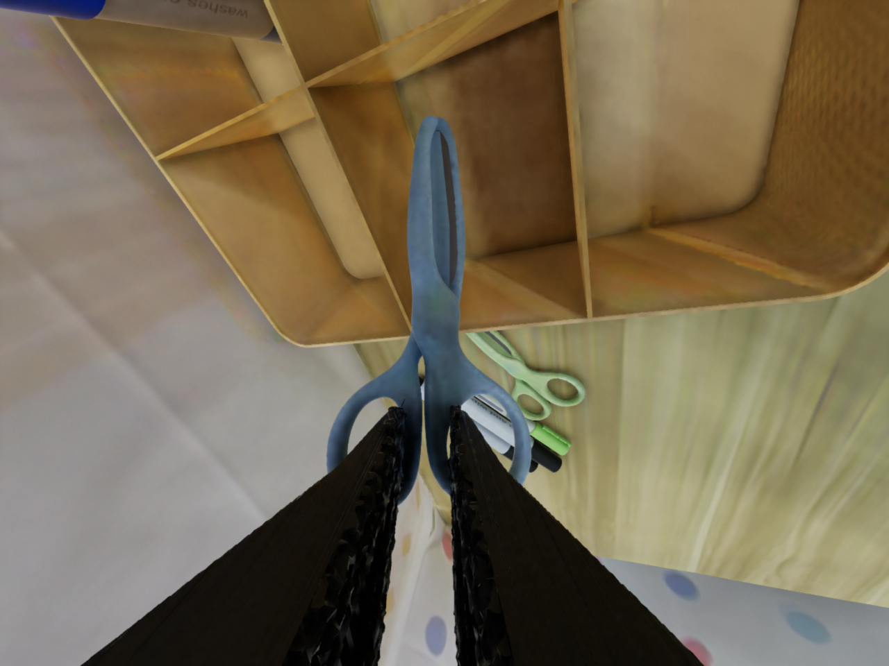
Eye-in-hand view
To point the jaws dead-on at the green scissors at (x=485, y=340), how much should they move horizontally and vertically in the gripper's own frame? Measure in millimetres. 36 mm right; 52 mm down
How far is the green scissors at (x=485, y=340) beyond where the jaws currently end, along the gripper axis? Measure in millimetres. 141 mm
